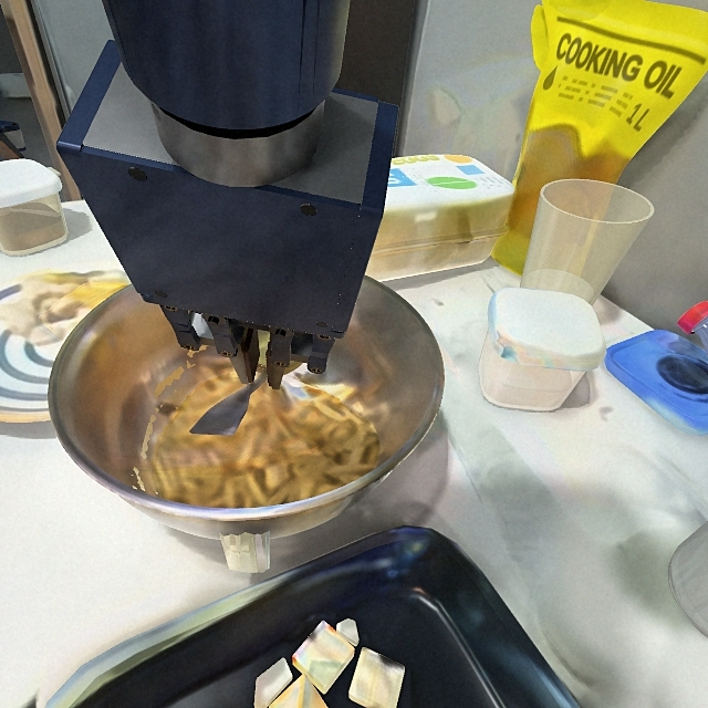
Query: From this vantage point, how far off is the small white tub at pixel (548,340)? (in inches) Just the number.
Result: 13.7
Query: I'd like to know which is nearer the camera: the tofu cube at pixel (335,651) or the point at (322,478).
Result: tofu cube at pixel (335,651)
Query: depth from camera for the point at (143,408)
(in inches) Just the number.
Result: 12.9
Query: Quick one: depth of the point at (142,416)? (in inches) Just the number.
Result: 12.8
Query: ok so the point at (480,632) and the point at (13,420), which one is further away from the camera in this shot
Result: point at (13,420)
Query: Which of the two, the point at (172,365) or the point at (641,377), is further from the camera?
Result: point at (641,377)
